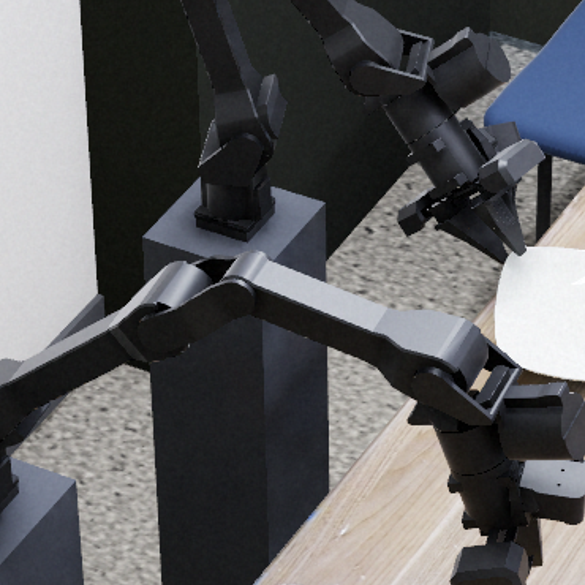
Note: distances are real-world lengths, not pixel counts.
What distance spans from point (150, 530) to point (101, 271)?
1.308 feet

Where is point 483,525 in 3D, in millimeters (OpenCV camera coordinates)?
(164, 201, 2937)

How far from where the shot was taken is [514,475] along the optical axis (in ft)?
9.53

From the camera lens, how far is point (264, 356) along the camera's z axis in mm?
3551

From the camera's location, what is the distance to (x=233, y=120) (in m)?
3.44

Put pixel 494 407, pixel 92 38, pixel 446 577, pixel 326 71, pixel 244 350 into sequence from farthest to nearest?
pixel 326 71, pixel 92 38, pixel 244 350, pixel 446 577, pixel 494 407

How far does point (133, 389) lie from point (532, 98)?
70.4 cm

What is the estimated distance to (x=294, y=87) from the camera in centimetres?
466.3

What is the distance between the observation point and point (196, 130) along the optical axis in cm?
443.7

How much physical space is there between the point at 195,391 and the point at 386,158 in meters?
1.45

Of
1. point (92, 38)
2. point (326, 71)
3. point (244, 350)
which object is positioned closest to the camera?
point (244, 350)

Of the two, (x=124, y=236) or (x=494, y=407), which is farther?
(x=124, y=236)

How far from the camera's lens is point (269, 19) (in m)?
4.53

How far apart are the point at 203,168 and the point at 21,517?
0.47 metres

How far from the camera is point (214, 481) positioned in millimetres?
3693

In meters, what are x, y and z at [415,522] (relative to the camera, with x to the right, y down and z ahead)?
(0.114, 0.214, 3.173)

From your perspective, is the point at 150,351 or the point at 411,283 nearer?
the point at 150,351

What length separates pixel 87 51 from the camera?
445.4cm

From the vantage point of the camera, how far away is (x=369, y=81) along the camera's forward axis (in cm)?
338.0

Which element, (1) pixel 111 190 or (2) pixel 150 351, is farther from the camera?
(1) pixel 111 190

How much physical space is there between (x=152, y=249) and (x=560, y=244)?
1.383 feet

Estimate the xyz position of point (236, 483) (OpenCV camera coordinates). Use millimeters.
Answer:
(-60, 205, 3677)

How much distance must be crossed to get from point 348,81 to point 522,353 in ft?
1.06
